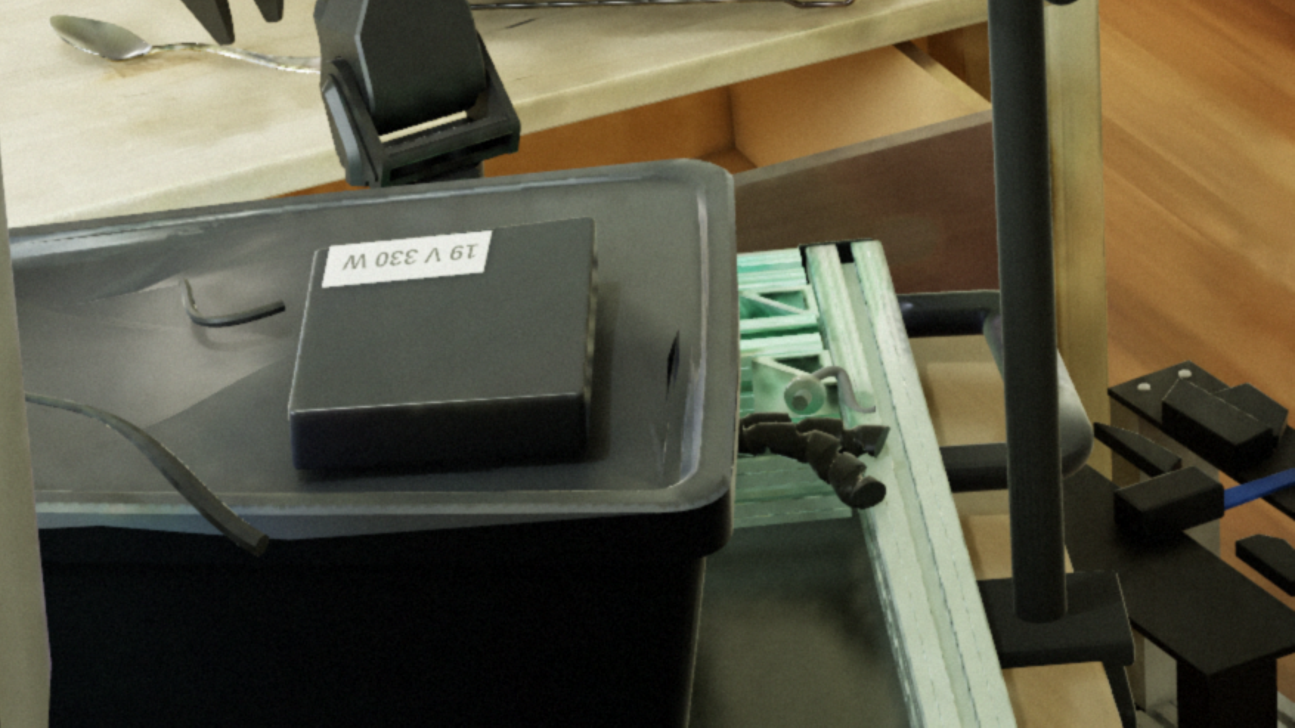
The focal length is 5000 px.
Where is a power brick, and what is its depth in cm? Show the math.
Position in the image: (517, 319)
Endpoints: (298, 352), (594, 334)
Span in pixels = √((594 - 298)² + (352 - 334)²) = 297 px
Actual span ≈ 12.8 cm
Distance = focal length · actual span / span in pixels = 5000 · 12.8 / 297 = 215.5 cm
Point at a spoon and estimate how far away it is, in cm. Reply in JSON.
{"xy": [107, 43], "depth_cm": 302.8}
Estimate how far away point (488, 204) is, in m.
2.333
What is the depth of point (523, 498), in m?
2.067
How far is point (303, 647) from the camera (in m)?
2.126
